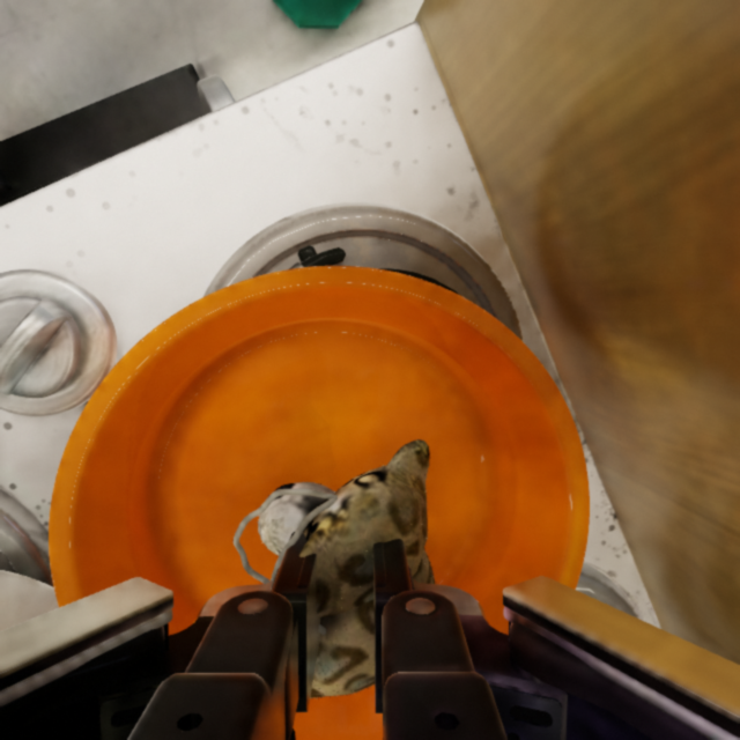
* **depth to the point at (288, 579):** 3.7 inches
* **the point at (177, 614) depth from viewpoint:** 7.0 inches
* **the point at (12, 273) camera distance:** 7.1 inches
